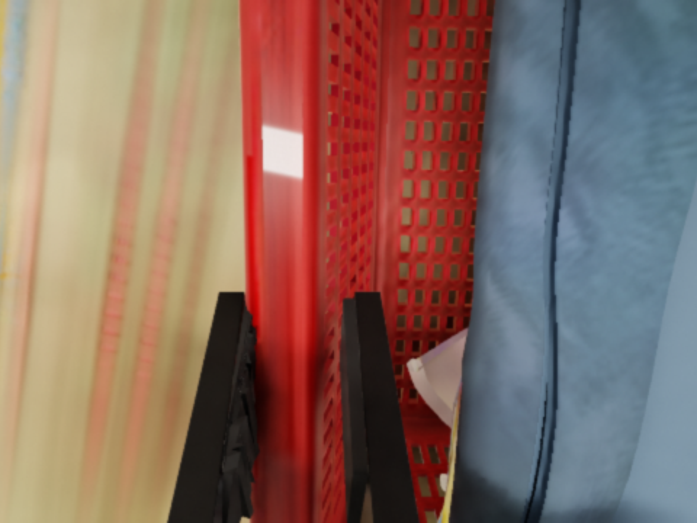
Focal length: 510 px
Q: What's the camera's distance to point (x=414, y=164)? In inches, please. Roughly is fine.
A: Roughly 8 inches from the viewpoint.
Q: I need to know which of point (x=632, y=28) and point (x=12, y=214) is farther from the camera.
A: My answer is point (x=12, y=214).
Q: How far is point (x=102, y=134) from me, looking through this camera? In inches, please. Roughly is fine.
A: It's 8 inches away.
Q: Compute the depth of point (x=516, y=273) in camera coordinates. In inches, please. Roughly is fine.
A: About 4 inches from the camera.
